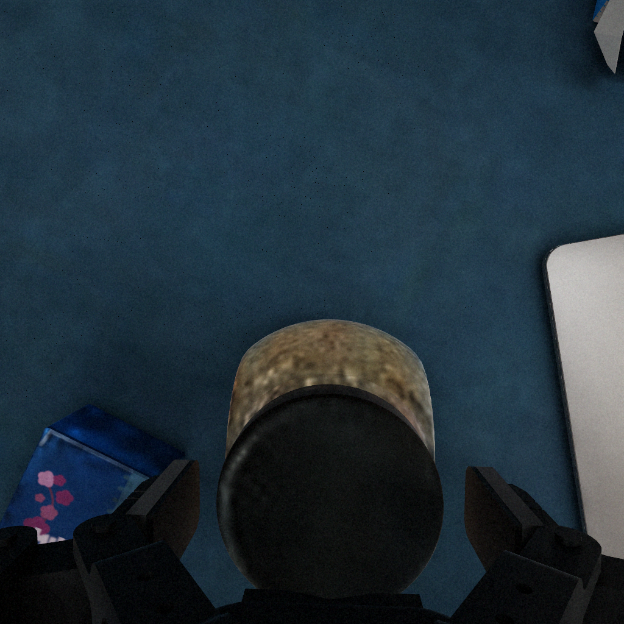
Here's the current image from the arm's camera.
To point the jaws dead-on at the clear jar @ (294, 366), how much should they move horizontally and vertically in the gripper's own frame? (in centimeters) 1.2 cm to the left, then 3.8 cm up
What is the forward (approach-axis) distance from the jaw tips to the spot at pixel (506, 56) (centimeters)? 7.7 cm
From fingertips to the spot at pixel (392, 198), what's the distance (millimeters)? 134 mm
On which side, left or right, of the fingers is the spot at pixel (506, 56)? Right
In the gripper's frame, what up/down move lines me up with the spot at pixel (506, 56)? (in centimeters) 16.9 cm up
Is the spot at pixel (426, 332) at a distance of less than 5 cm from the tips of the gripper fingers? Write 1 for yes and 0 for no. 0
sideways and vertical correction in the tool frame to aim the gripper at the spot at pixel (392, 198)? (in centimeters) 2.9 cm to the right, then 10.5 cm up
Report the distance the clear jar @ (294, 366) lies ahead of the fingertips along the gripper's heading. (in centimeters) 0.6 cm
